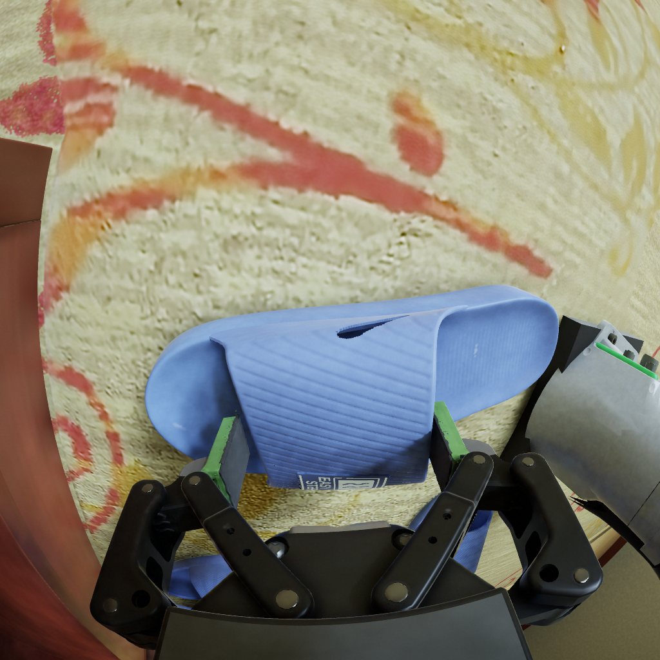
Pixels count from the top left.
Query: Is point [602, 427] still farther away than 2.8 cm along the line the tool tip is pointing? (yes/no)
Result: no
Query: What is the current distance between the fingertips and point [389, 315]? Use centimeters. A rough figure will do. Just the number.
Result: 6
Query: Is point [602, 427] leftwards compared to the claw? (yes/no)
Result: no
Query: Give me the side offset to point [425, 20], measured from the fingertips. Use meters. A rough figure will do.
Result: 0.06 right
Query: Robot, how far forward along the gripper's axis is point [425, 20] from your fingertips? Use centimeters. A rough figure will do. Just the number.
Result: 6
